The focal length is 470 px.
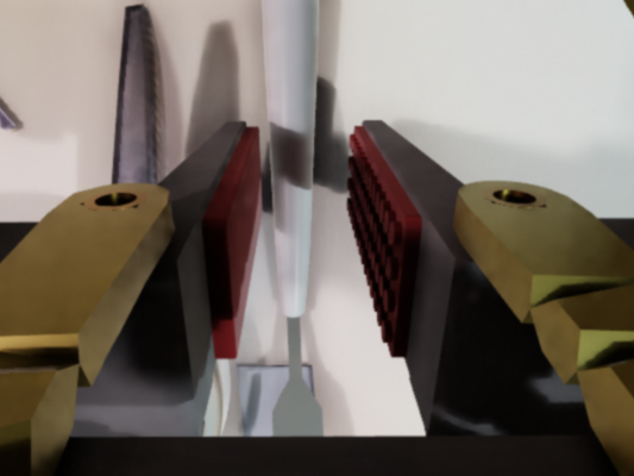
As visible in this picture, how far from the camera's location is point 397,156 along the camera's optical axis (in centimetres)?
7.9

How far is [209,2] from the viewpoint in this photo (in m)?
0.117

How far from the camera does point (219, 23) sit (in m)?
0.118

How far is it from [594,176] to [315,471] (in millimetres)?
130

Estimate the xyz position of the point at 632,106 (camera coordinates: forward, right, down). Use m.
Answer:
(0.126, 0.082, -0.034)

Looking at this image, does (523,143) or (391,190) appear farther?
(523,143)

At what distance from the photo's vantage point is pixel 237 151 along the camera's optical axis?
8.5cm

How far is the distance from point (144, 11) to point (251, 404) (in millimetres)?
101

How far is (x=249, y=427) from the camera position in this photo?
5.13 inches

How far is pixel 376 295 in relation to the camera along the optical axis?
7.3 cm

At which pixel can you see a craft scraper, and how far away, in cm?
(290, 56), 10.8 cm

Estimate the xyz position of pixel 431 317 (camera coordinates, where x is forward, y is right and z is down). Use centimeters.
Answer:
(5.4, 1.3, 0.9)

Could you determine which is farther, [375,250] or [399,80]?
[399,80]

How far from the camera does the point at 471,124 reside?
0.408 ft

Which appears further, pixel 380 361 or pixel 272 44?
pixel 380 361

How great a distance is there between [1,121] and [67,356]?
0.387 feet

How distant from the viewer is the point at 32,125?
11.9 centimetres

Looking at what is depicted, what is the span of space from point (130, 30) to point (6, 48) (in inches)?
1.86
